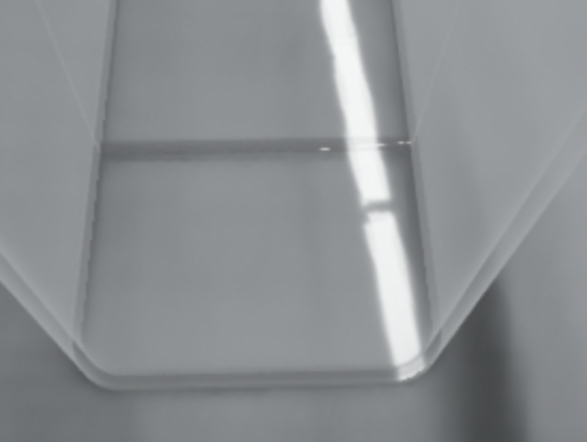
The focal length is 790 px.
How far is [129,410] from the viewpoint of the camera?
0.123 meters

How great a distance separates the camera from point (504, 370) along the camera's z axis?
0.127 meters

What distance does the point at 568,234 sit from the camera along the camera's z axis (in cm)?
13.7

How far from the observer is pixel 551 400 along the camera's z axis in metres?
0.125

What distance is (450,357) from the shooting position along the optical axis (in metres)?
0.128

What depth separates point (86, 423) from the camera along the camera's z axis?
12.2 centimetres
